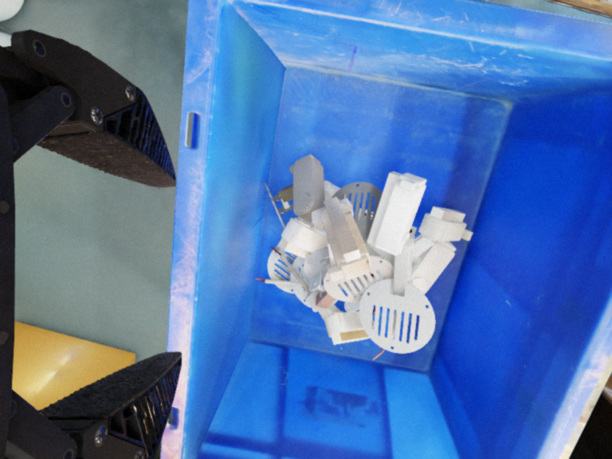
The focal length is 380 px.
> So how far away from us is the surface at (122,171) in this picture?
Approximately 16.1 cm
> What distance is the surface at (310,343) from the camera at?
Approximately 50.9 cm
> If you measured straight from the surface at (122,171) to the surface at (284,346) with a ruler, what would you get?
Approximately 39.4 cm
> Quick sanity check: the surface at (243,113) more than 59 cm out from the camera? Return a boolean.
False
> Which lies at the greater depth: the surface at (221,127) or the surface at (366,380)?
The surface at (366,380)
